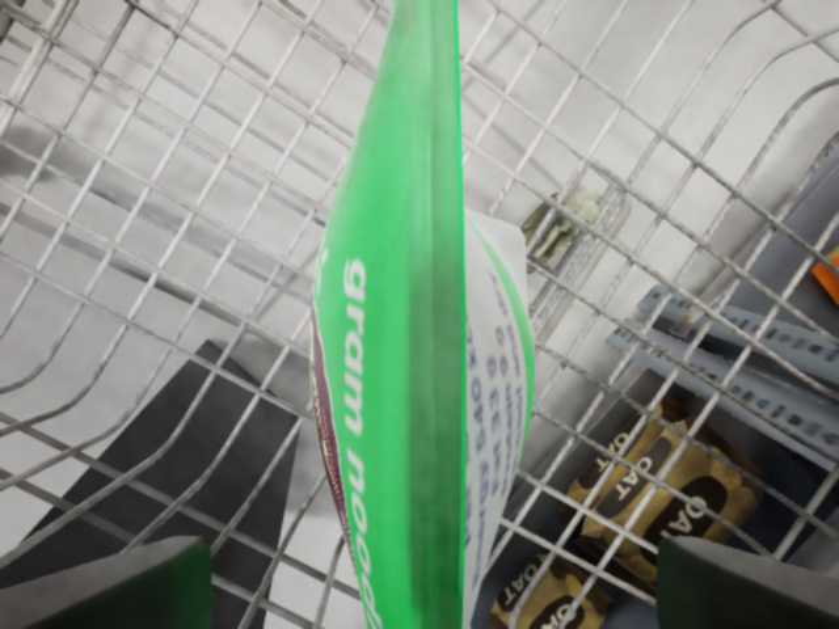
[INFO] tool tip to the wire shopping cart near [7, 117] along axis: 293 mm
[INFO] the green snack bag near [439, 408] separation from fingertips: 26 mm
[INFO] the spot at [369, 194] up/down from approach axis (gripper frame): Up 50 mm
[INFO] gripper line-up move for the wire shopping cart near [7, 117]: Left 204 mm, up 105 mm
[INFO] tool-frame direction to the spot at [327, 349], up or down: Up
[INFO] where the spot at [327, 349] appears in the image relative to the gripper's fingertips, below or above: Above
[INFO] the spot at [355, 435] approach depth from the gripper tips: 57 mm
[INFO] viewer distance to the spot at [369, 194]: 143 mm
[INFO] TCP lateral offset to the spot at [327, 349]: Left 21 mm
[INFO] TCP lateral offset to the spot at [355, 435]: Left 14 mm
